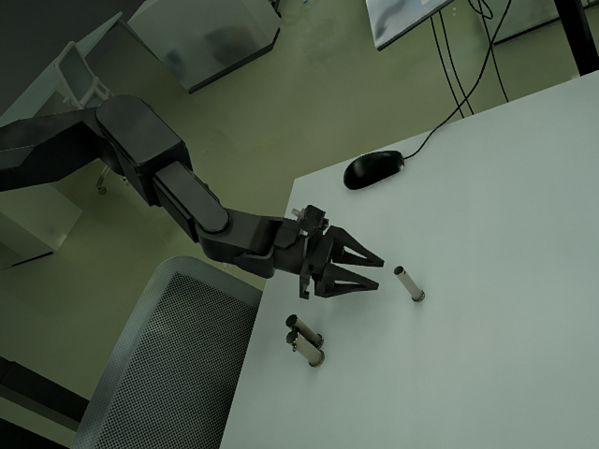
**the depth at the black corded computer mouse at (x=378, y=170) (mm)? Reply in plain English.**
The image puts the black corded computer mouse at (x=378, y=170) at a depth of 879 mm.

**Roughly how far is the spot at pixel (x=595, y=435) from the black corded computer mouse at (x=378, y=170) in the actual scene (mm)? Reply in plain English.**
The estimated distance from the black corded computer mouse at (x=378, y=170) to the spot at pixel (x=595, y=435) is 523 mm.

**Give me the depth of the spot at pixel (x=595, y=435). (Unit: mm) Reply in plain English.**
The spot at pixel (x=595, y=435) lies at roughly 469 mm from the camera.

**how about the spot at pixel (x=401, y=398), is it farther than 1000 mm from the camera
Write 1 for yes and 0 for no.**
0

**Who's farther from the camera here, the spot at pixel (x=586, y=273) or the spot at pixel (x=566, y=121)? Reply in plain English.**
Measured from the camera, the farther of the spot at pixel (x=586, y=273) and the spot at pixel (x=566, y=121) is the spot at pixel (x=566, y=121).

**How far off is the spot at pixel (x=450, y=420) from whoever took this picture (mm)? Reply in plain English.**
The distance between the lens and the spot at pixel (x=450, y=420) is 554 mm.

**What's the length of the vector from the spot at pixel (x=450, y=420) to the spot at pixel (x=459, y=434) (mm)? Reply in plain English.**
In the real scene, the spot at pixel (x=450, y=420) and the spot at pixel (x=459, y=434) are separated by 18 mm, point to point.

